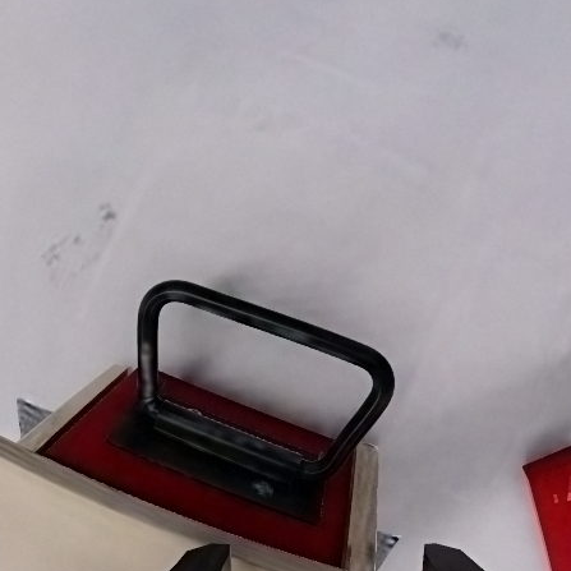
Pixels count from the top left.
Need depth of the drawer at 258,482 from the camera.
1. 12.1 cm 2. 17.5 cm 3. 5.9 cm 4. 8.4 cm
2
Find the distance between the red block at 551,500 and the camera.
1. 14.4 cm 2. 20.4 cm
2
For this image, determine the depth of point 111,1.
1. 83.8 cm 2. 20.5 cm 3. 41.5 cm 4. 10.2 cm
2
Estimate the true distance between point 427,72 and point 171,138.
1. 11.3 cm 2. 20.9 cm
1
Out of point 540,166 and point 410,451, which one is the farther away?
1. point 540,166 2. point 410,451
2
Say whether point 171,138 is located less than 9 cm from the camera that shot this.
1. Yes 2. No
2
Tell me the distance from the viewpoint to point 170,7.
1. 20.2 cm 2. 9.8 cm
1
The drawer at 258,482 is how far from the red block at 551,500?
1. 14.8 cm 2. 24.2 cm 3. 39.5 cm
1
